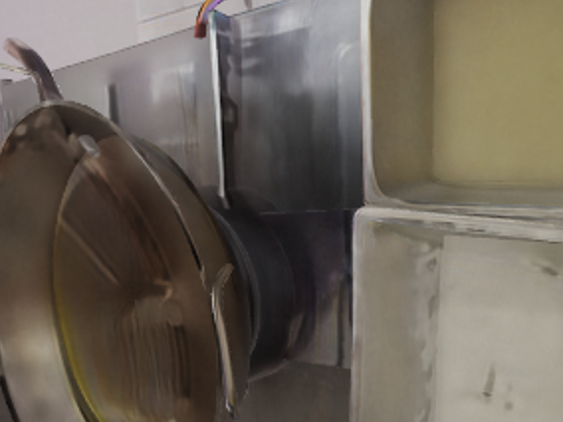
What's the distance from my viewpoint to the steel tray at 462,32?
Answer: 808 mm.
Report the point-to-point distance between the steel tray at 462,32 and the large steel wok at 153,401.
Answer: 569 mm.
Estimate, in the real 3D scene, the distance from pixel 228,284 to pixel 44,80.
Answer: 522 mm.
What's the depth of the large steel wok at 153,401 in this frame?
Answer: 948 mm.
